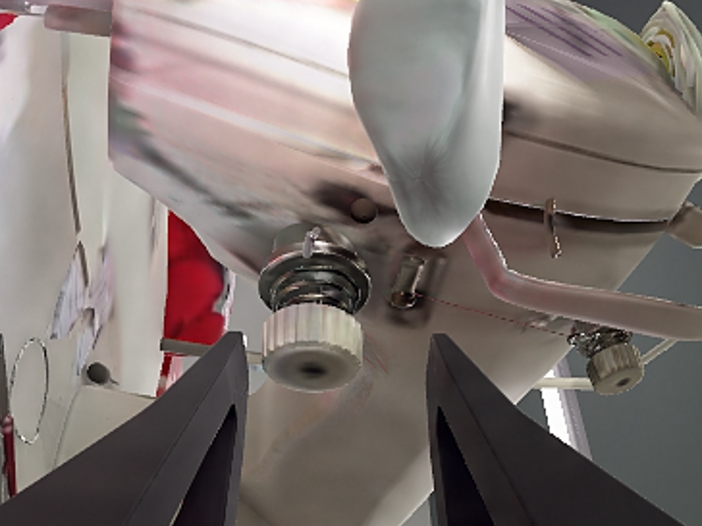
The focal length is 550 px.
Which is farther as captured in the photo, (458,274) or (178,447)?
(458,274)

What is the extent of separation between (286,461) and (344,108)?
18.9 cm

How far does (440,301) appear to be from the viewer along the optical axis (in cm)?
13.5

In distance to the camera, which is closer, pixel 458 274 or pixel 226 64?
pixel 226 64

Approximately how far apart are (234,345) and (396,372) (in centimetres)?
7.8

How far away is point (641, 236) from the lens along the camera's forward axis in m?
0.132

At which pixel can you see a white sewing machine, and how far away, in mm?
(400, 153), 47 mm

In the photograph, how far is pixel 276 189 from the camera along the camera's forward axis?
0.405 ft

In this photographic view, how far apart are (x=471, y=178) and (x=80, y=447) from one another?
32.2cm

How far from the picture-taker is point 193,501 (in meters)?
0.091

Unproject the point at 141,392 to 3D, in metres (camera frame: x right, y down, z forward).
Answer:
(-0.241, 0.152, 0.595)

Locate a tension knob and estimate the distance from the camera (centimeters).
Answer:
(294, 345), 10.5 centimeters

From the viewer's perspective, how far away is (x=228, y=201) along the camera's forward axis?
0.130 meters

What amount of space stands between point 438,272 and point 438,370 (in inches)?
1.48

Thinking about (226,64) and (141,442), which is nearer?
(141,442)

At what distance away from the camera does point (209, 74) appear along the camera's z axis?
0.110 metres

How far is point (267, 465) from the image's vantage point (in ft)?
0.847

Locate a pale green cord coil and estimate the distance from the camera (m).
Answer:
[685,54], 0.119 m

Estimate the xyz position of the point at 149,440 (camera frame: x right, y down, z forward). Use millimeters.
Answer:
(-26, 23, 66)

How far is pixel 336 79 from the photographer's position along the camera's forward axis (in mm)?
103
